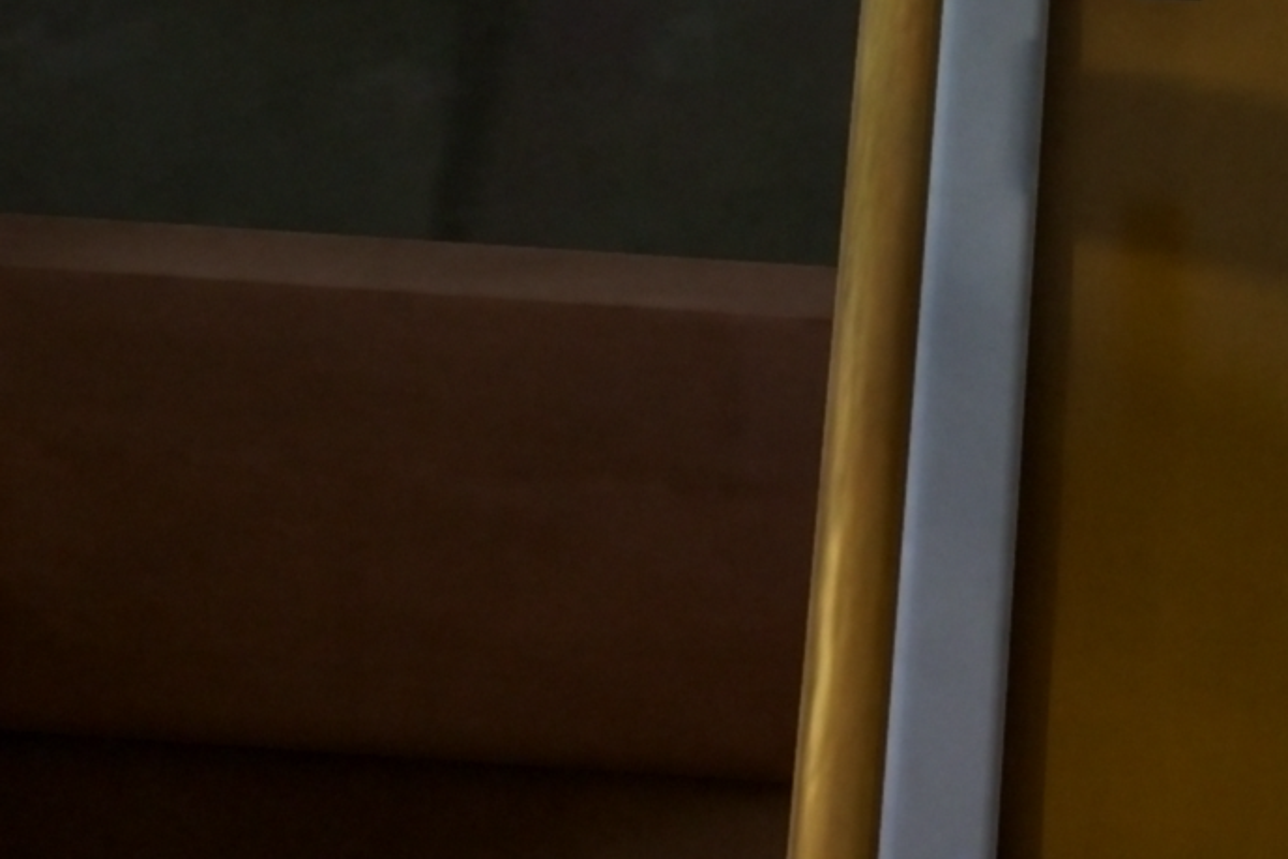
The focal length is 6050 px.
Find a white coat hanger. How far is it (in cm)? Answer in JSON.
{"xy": [965, 435], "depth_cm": 59.6}
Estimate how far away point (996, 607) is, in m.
0.58
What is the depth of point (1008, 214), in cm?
61.3
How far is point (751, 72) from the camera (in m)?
1.74
